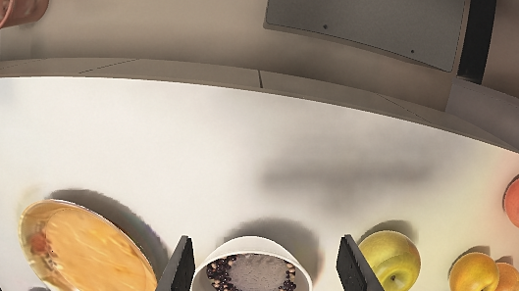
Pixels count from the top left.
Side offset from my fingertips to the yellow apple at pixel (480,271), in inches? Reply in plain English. The lateral move that lines the hand up with the yellow apple at pixel (480,271) is 11.6 inches to the right.
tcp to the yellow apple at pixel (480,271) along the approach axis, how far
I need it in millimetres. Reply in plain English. Ignoring sideways offset, the yellow apple at pixel (480,271) is ahead of the fingertips along the tool axis by 80 millimetres.
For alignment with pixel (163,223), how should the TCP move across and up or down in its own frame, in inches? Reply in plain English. The in-plane displacement from the gripper axis to pixel (163,223) amounts to 4.3 inches to the left and 2.3 inches down.
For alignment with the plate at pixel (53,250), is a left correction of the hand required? yes
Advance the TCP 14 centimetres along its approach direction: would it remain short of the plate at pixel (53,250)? no
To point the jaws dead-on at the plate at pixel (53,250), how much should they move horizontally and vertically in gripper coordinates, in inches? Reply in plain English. To center the plate at pixel (53,250) on the tool axis, the gripper moves 10.6 inches to the left and 3.8 inches down.
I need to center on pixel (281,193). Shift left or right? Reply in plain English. To reach pixel (281,193), the hand has to go right.
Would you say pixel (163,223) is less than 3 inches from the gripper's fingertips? no
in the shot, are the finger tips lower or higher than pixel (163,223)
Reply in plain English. The finger tips are lower in the shot.
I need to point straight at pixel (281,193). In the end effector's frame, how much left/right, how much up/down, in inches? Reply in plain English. The alignment correction needed for pixel (281,193) in gripper coordinates is 0.8 inches to the right and 0.7 inches down.
